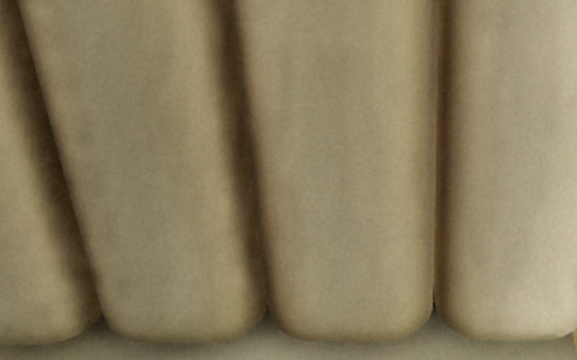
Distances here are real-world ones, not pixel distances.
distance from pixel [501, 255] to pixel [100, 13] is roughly 40 mm
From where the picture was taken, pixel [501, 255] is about 87 mm away.
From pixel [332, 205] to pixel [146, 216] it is 16 mm.
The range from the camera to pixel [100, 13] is 74 mm.
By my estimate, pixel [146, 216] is 86 mm from the camera.
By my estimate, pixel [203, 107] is 80 mm from the camera.
